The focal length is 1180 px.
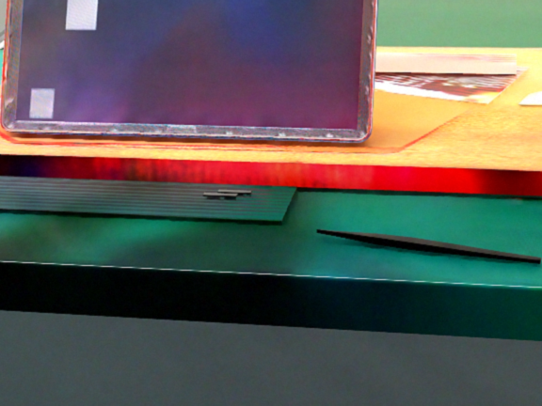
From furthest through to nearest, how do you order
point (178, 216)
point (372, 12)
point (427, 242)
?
point (372, 12) → point (178, 216) → point (427, 242)

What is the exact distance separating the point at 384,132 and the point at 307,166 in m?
0.076

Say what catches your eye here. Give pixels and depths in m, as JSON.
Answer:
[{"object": "flat strip", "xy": [503, 68], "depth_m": 0.908}]

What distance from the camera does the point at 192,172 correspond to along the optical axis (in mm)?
753

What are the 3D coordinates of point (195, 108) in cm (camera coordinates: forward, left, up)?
(78.9, 5.1, 6.3)

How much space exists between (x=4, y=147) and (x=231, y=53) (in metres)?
0.165

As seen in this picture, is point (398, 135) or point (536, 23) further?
point (536, 23)

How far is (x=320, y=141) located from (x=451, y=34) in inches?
17.57

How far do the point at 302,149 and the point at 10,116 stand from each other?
207 millimetres

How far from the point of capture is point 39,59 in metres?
0.812

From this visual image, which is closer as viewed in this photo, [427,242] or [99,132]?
[427,242]

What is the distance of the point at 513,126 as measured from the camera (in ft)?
2.589

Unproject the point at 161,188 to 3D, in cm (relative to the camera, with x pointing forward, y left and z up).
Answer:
(74.4, 6.9, 0.9)

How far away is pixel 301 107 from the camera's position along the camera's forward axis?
2.545 feet

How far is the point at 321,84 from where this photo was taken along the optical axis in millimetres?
774

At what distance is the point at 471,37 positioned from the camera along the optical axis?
3.799 ft

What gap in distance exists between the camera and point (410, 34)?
46.34 inches

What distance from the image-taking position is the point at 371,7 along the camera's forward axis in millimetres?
770
